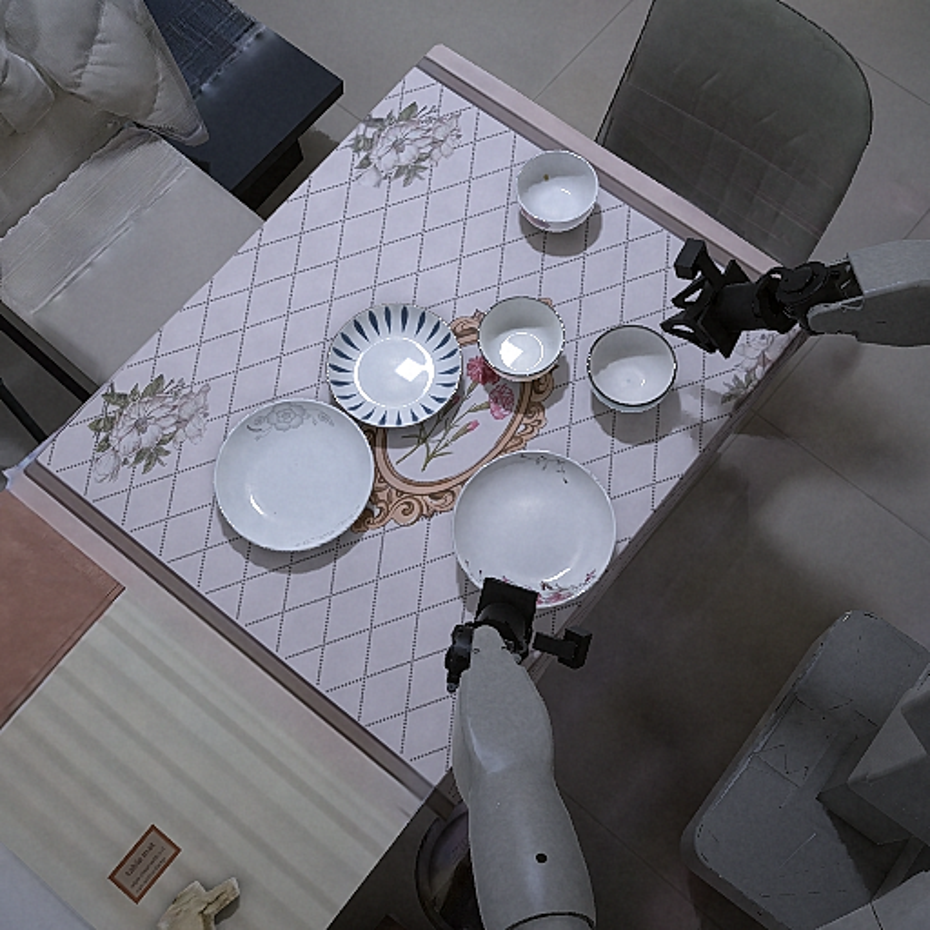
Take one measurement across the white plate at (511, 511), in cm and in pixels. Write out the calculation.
Physical size ~ 20.8 cm
Edges: (455, 501), (613, 552)
Apparent size = sqrt((613 - 455)**2 + (552 - 501)**2) = 166 px
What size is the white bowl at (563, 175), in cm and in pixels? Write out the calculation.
Physical size ~ 11.4 cm
Edges: (515, 190), (597, 190)
Apparent size = 597 - 515 = 82 px
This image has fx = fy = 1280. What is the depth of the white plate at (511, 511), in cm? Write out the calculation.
Distance = focal length * physical size / apparent size = 1280 * 20.8 / 166 = 160.4 cm
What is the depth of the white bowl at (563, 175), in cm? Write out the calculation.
Distance = focal length * physical size / apparent size = 1280 * 11.4 / 82 = 178.0 cm
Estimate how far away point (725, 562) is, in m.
2.403
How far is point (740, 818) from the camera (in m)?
2.011
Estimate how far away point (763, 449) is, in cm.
247.4
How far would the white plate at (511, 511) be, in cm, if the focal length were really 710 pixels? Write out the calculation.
Distance = focal length * physical size / apparent size = 710 * 20.8 / 166 = 89.0 cm
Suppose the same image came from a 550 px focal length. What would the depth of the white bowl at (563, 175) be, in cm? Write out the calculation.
Distance = focal length * physical size / apparent size = 550 * 11.4 / 82 = 76.5 cm
